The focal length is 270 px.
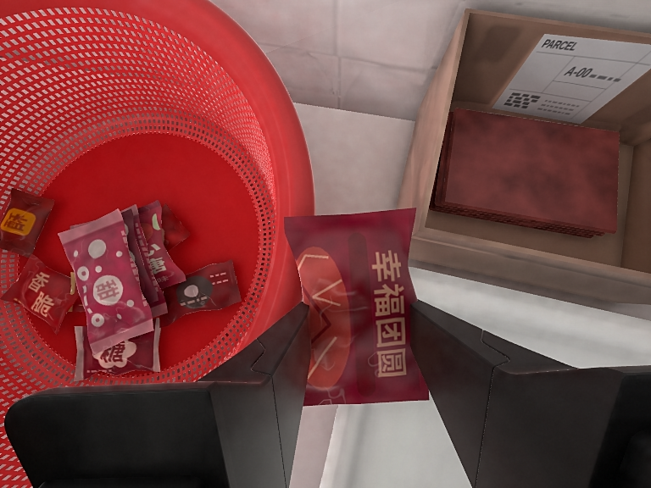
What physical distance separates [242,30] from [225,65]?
22 millimetres

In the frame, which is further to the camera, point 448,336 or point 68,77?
point 68,77

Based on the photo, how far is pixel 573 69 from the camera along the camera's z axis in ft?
0.63

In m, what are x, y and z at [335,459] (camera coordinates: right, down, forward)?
(0.005, 0.107, 0.132)

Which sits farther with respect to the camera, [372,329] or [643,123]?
[643,123]

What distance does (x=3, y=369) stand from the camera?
0.712 feet

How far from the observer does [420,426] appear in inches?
5.81

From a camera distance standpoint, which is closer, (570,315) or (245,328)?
(570,315)

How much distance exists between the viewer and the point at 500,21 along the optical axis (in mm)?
171

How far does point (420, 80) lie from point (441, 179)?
0.312 ft

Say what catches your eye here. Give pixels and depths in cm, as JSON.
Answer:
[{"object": "red candy packet", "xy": [214, 280], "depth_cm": 23.2}, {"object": "dark red packet", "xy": [360, 296], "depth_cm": 9.6}, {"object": "dark red block", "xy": [493, 150], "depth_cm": 23.0}]

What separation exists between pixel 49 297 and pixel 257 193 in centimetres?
19.8

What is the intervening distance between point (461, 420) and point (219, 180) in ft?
0.84

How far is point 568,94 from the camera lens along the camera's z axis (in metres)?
0.21

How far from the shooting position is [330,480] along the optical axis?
13.1 centimetres

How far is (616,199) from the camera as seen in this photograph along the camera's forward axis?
0.719ft

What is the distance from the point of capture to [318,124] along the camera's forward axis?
0.27 meters

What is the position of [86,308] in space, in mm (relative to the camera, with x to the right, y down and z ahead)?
(-173, 47, 193)
